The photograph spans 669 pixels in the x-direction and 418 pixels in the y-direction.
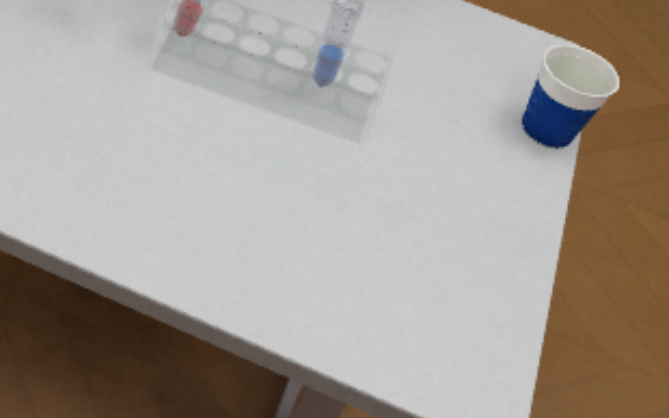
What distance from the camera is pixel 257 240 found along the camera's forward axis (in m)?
1.044

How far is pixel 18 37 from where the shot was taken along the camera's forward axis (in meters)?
1.131

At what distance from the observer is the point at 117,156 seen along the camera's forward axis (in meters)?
1.062

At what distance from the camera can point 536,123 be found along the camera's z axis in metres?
1.233

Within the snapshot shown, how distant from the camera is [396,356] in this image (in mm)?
1002

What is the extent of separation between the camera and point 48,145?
3.431 ft

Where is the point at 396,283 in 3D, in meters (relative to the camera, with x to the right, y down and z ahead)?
(0.052, 0.065, 1.058)

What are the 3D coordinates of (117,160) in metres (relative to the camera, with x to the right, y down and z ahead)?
(-0.197, -0.044, 1.058)

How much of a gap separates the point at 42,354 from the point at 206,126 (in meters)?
0.714

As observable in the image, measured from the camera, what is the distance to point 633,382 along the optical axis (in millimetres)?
2010

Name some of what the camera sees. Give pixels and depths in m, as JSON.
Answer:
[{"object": "test tube", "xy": [339, 5], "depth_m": 1.108}]

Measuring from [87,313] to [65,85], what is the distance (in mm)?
732

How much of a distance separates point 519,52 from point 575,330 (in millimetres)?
816

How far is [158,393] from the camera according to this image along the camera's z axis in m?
1.717

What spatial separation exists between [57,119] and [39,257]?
159 mm
